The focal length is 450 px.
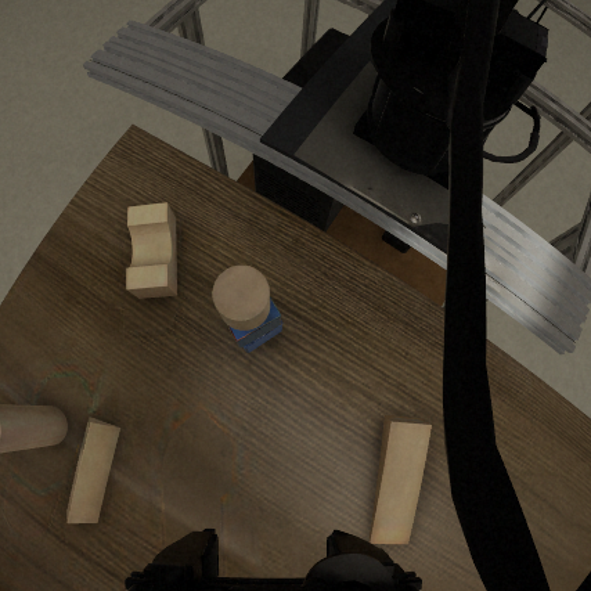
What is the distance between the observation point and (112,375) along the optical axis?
0.300m

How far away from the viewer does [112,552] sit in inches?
10.58

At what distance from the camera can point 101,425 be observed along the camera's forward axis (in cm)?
27.6

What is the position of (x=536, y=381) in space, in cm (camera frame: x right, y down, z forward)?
(18.9, 6.2, 31.5)

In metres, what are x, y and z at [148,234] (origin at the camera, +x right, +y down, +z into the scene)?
(-0.102, -0.044, 0.304)

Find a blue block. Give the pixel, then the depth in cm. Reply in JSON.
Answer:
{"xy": [240, 335], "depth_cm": 25.3}

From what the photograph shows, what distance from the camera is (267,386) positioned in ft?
0.999

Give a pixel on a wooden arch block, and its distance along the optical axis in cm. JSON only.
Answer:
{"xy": [154, 222], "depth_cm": 29.7}

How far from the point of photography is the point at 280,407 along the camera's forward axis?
30.1 cm

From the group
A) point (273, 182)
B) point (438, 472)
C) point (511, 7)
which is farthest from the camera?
point (273, 182)

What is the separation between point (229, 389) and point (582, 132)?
0.414m

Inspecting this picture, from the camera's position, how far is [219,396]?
0.301 meters

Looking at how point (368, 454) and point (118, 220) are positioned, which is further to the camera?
point (118, 220)

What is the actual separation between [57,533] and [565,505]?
0.399 metres

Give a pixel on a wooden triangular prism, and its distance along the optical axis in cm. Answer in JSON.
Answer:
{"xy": [92, 475], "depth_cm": 26.9}

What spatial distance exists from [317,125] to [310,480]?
0.267 m

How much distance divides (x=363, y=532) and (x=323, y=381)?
0.365 ft

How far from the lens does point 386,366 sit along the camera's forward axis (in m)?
0.312

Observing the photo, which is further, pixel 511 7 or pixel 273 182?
pixel 273 182

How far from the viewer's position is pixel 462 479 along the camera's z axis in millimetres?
33
